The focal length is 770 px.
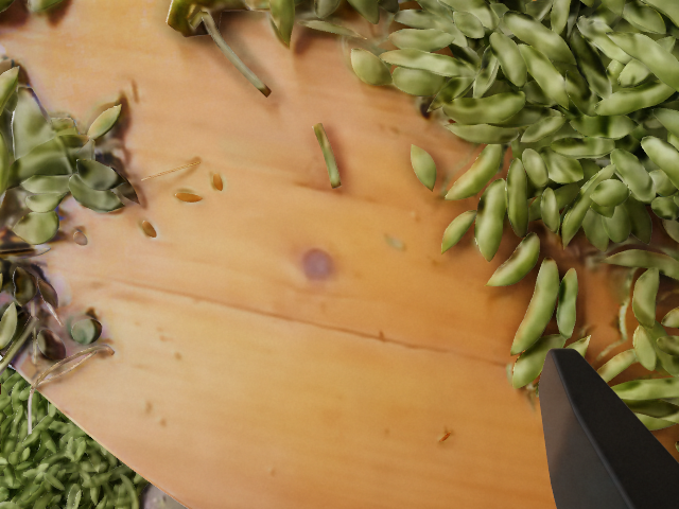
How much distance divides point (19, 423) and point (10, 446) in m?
0.03

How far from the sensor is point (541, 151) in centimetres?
38.6

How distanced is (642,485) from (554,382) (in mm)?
23

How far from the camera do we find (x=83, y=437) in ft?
3.56

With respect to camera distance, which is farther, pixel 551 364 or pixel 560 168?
pixel 560 168

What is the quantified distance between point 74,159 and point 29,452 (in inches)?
32.17

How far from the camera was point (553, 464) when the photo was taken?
0.376 feet

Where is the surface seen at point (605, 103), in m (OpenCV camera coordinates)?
(0.126, -0.072, 0.364)

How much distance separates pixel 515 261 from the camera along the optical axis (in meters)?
0.38

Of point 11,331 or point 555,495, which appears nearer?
point 555,495

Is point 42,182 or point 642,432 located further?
point 42,182

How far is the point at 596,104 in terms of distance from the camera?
36.6 cm

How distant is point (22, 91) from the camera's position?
394mm

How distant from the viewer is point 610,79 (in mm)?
371

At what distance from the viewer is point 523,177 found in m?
0.38

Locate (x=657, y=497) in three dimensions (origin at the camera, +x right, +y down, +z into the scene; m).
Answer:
(0.038, 0.029, 0.091)

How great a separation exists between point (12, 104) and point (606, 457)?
0.37 meters

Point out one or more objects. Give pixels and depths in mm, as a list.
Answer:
- green pods [35,144]: 386 mm
